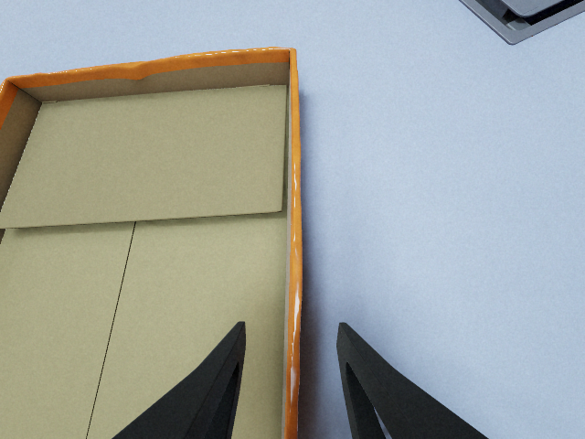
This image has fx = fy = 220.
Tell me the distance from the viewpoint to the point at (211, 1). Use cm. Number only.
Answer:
24.0
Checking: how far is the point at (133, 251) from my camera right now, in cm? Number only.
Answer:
16.8
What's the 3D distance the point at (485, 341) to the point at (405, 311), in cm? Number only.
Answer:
4.4
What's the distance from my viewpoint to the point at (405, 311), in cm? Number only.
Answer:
13.5
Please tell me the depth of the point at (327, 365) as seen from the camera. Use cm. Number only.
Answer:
13.3
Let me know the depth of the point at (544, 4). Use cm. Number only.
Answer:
17.8
